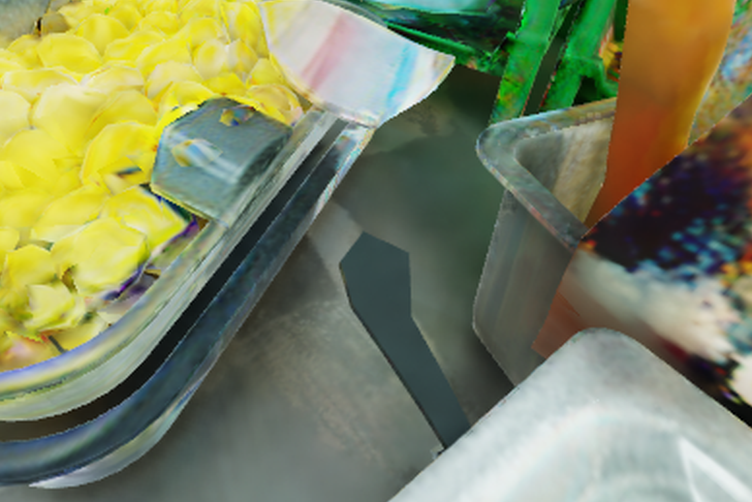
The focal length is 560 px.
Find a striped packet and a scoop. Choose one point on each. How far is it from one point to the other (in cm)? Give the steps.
Striped packet: pixel (345, 80), depth ~ 24.5 cm
Scoop: pixel (198, 185), depth ~ 19.8 cm
Gap across the image ~ 6.8 cm
Depth gap = 24.5 - 19.8 = 4.7 cm
Straight-line distance = sqrt(gap across the image**2 + depth gap**2) = sqrt(6.8**2 + 4.7**2) = 8.3 cm
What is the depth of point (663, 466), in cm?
10.1
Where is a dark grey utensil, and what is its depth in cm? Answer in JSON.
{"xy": [376, 301], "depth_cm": 10.7}
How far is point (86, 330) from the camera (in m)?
0.20
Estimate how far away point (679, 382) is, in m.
0.11
